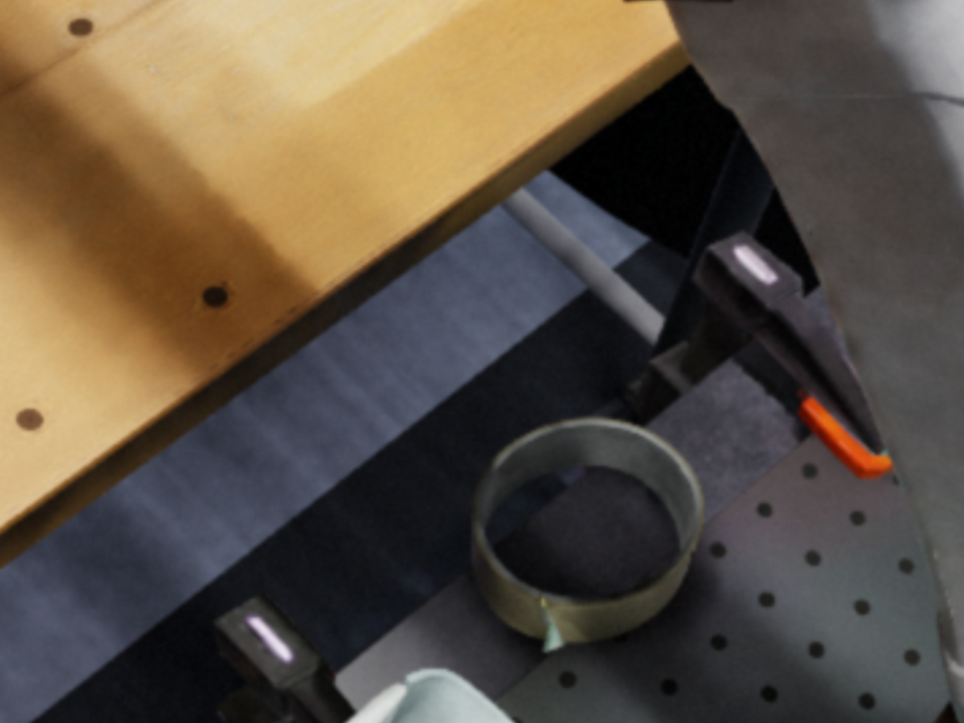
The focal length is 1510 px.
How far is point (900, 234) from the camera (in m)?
0.269
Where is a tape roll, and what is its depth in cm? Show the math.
Position in the image: (629, 605)
Edges: (471, 554), (703, 503)
Size in the image = √((703 - 471)² + (554 - 503)²) = 238 px
True size ≈ 8.3 cm
Distance from the camera = focal length × true size / size in the image = 1510 × 8.3 / 238 = 52.7 cm
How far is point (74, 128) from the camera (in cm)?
57.3
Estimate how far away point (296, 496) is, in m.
1.460
